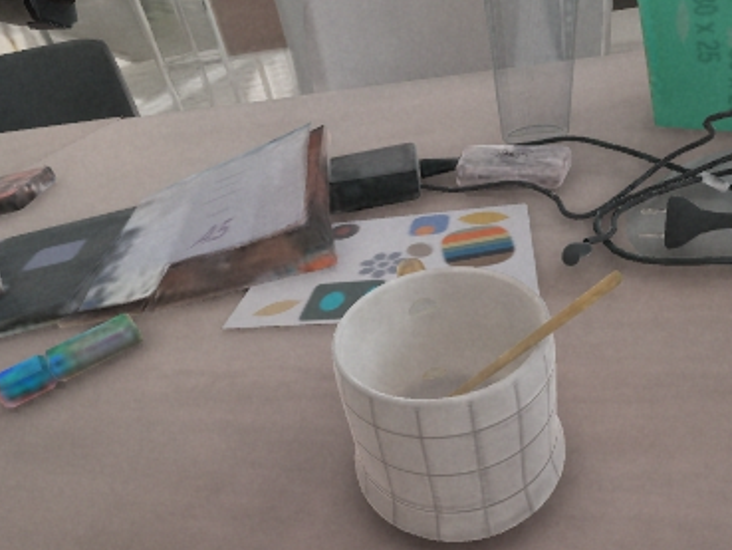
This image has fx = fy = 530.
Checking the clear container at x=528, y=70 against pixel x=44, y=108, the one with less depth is the clear container at x=528, y=70.
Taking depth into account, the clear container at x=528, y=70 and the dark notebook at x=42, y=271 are 0.451 m apart.
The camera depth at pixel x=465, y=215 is 0.424 m.
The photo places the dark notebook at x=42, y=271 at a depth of 0.476 m.
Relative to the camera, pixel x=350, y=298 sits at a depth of 0.357 m.
